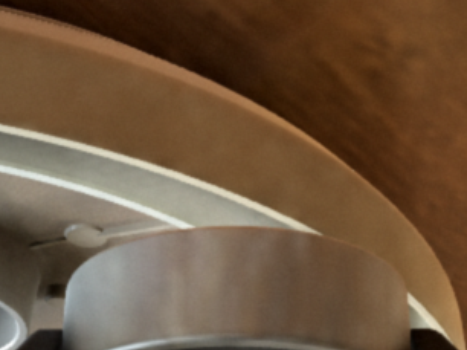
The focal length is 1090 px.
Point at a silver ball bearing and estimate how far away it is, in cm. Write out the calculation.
Location: (182, 347)
Edge pixels: (62, 333), (410, 333)
Span in pixels = 410 - 62 = 348 px
True span: about 3.0 cm
Distance = focal length * true span / span in pixels = 1090 * 3.0 / 348 = 9.4 cm
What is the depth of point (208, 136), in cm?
13.0
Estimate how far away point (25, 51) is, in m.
0.124
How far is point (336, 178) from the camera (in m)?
0.143
